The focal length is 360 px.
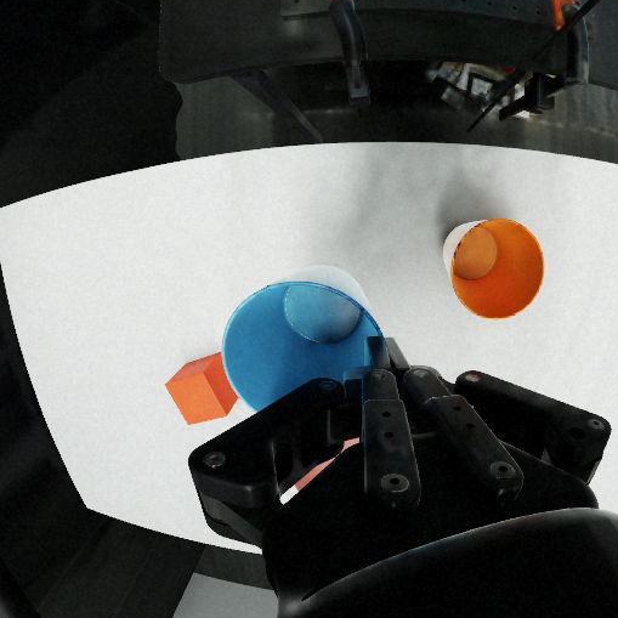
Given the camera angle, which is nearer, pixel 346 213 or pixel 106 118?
pixel 346 213

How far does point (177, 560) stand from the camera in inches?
50.47

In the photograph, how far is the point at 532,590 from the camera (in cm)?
2.6

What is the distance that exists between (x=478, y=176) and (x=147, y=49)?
4.124 feet

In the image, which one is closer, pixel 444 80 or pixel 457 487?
pixel 457 487

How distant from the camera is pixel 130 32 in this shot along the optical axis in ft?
2.735

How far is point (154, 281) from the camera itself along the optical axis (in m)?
0.386

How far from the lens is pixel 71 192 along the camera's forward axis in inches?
14.54

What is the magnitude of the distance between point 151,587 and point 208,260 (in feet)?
4.733

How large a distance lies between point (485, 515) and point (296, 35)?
0.367 metres

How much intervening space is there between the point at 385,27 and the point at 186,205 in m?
0.264

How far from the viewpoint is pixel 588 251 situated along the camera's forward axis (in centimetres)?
29.7

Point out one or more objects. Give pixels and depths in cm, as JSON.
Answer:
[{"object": "orange cup", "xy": [502, 255], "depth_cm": 30.4}]

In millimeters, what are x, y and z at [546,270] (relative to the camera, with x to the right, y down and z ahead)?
(240, -40, 312)

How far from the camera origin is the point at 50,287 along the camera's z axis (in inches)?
16.44

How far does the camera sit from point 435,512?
0.219 ft

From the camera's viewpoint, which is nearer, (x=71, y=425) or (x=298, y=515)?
(x=298, y=515)

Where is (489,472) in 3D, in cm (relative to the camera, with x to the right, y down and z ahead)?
(4.0, 3.6, 6.9)
